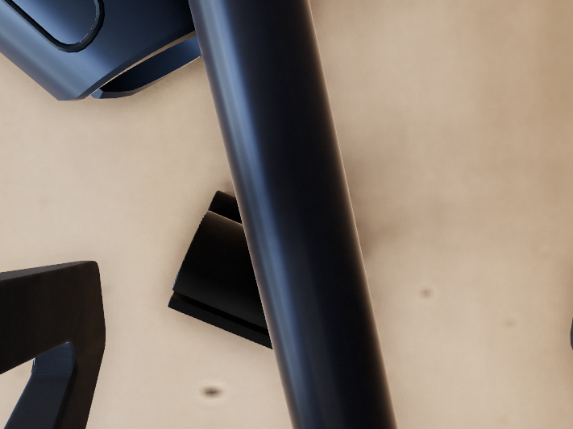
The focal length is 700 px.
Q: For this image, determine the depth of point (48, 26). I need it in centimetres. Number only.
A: 9.7
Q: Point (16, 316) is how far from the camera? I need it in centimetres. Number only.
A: 7.7
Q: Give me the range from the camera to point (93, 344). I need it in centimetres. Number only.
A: 10.4
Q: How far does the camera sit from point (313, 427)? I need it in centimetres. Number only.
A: 9.6
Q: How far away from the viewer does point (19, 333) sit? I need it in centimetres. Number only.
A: 7.8
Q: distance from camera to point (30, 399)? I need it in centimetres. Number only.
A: 9.2
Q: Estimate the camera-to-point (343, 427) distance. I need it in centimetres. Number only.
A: 9.4
